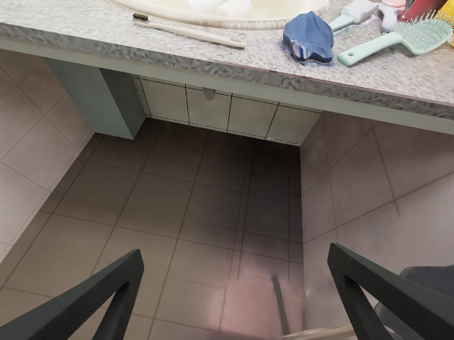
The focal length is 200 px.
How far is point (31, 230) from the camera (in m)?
0.870
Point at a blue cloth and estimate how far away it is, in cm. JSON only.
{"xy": [303, 33], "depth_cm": 29.3}
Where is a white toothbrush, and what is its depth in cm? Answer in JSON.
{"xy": [206, 35], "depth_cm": 29.6}
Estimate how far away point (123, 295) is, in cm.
9.0
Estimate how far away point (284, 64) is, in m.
0.289
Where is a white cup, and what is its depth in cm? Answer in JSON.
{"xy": [228, 8], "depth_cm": 45.6}
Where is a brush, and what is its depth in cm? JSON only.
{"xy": [359, 10], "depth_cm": 37.4}
